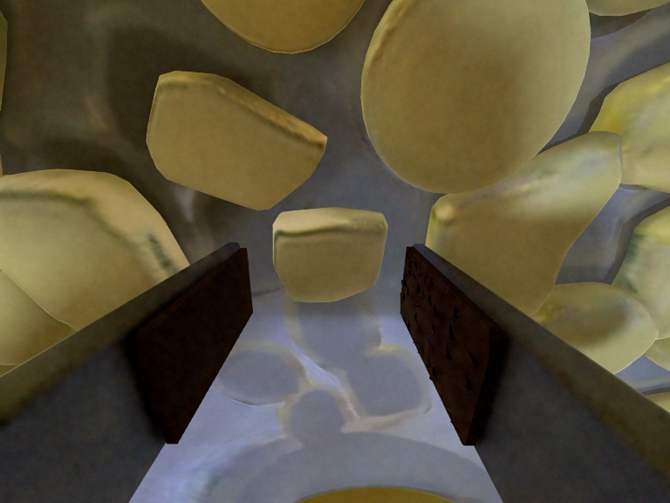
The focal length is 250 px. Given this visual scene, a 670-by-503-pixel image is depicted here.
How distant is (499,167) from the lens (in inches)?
2.40

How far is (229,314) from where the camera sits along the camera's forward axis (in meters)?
0.069

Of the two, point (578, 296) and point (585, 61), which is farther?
point (578, 296)

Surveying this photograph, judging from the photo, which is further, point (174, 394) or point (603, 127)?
point (603, 127)

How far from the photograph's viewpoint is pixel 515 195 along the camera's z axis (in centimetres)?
7.1

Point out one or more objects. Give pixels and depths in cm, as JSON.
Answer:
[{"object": "small dough chunk", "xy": [331, 251], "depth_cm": 7.4}]

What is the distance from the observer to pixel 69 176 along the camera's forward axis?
0.070 meters

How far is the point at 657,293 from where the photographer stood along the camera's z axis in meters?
0.088

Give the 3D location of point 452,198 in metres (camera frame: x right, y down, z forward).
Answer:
(0.037, -0.017, 0.080)

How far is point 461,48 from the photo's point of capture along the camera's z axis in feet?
0.158

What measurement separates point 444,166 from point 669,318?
10.4 cm

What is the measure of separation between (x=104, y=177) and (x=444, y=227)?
0.343 ft

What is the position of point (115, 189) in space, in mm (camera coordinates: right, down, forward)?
(-66, -19, 77)

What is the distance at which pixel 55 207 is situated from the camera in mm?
66

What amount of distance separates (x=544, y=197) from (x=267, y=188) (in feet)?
0.250

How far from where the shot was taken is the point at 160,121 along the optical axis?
0.062 meters

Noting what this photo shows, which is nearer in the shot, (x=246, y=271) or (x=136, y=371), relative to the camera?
(x=136, y=371)
